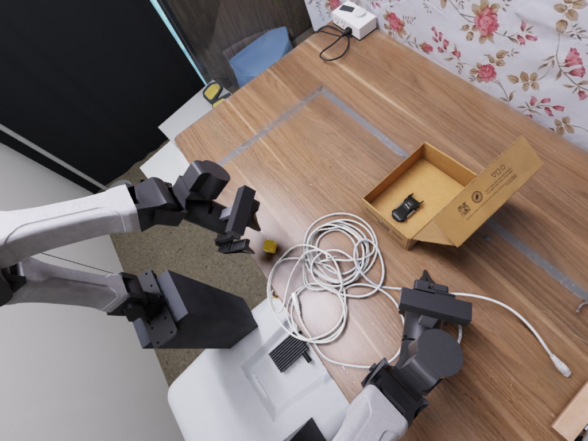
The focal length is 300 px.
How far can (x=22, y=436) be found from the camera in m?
0.865

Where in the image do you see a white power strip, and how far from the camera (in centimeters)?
(348,17), 94.2 centimeters

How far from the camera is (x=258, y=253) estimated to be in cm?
75.0

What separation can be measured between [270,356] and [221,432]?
0.985 feet

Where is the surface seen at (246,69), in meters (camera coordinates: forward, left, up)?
(2.040, 0.328, 1.035)

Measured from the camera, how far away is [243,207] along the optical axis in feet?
1.749

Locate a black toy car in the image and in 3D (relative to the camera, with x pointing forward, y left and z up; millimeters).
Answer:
(405,211), at (682, -255, 22)

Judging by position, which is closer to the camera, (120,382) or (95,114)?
(120,382)

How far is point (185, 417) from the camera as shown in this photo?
43.52 inches

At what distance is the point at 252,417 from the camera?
1.052m

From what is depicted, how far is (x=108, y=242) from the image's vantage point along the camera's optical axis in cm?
195.3

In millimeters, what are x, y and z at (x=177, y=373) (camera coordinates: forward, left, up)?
(1550, 607, -795)

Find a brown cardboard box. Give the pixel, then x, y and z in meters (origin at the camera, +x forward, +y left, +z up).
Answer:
[427,176], at (0.713, -0.319, 0.105)

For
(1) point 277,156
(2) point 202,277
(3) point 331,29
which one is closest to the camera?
(1) point 277,156

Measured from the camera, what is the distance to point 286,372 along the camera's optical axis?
3.644 feet

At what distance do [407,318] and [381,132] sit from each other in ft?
1.652

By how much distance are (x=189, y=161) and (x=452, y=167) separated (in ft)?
2.403

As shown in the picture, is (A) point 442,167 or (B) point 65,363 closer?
(A) point 442,167

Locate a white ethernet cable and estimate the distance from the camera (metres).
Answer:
(305, 251), 0.709 metres

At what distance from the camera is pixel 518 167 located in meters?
0.473

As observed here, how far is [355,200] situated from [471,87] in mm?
434
